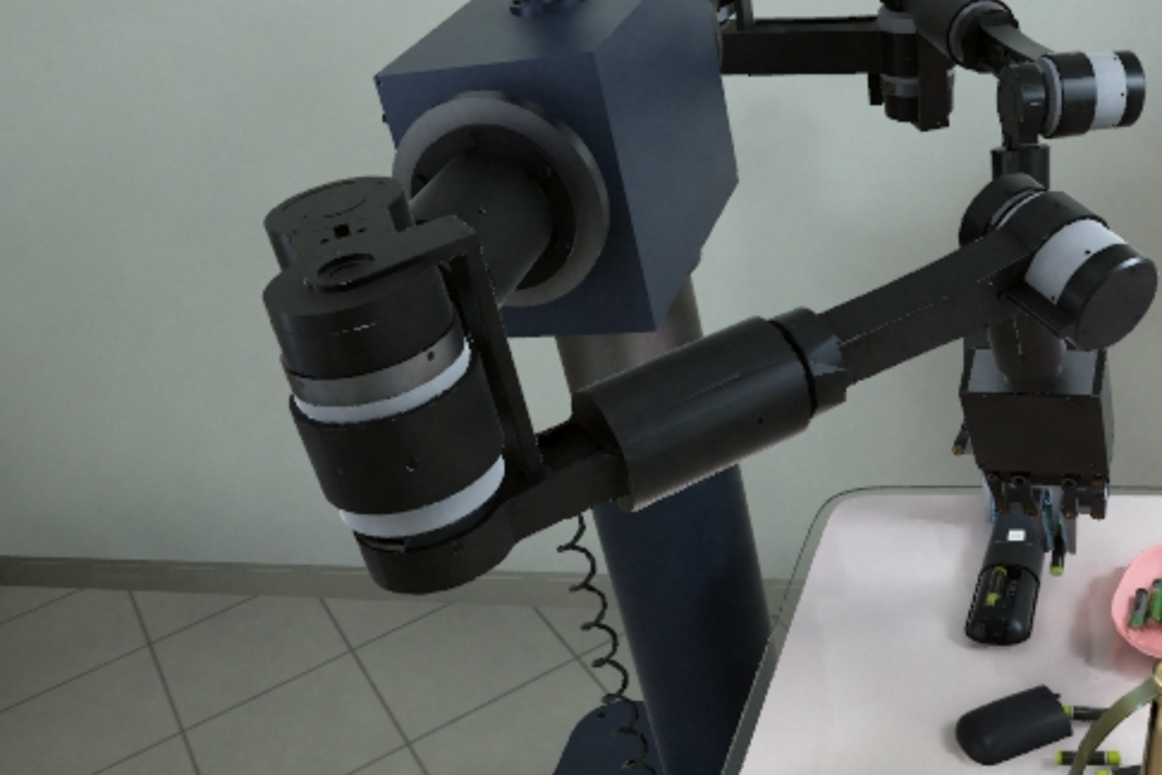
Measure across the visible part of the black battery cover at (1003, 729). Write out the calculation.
True span ~ 8.0 cm
Opposite edges: (961, 746), (1063, 706)
Span in pixels = sqrt((1063 - 961)**2 + (746 - 706)**2) = 110 px
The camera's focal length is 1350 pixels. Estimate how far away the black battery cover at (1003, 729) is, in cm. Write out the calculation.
Distance from the camera = focal length * true span / span in pixels = 1350 * 8.0 / 110 = 98.2 cm
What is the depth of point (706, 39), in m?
1.224
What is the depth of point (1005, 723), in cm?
98.0
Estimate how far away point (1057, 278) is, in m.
0.728
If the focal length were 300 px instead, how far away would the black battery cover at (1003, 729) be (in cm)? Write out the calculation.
Distance from the camera = focal length * true span / span in pixels = 300 * 8.0 / 110 = 21.8 cm
